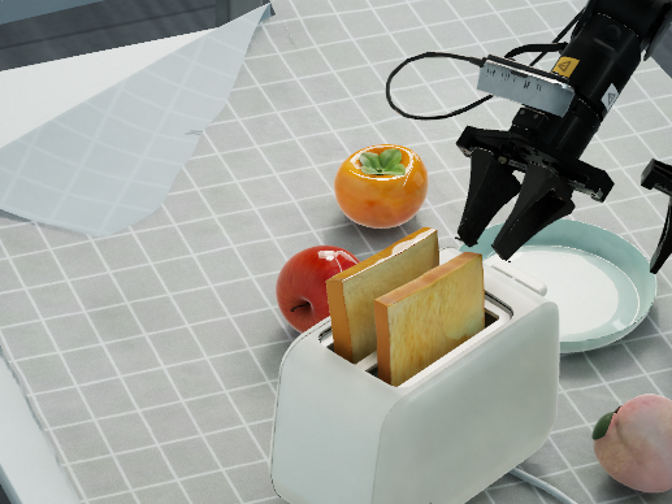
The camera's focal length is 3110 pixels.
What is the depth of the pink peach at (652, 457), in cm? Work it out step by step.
Actual span ≈ 7.8 cm
Opposite edges: (622, 405), (670, 488)
Span in the image = √((670 − 622)² + (488 − 405)²) = 96 px
Depth = focal length × actual span / span in the image = 3110 × 7.8 / 96 = 252.7 cm
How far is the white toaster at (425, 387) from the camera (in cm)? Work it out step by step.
Actual span ≈ 26.6 cm
Opposite edges: (277, 494), (549, 300)
Span in the image = √((549 − 277)² + (494 − 300)²) = 334 px
Depth = focal length × actual span / span in the image = 3110 × 26.6 / 334 = 247.7 cm
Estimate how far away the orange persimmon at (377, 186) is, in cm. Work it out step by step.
Actual span ≈ 8.5 cm
Opposite edges: (334, 186), (428, 186)
Span in the image = 428 − 334 = 94 px
Depth = focal length × actual span / span in the image = 3110 × 8.5 / 94 = 281.2 cm
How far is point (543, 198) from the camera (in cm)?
245.4
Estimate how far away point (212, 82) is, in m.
2.987
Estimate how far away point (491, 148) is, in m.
2.494
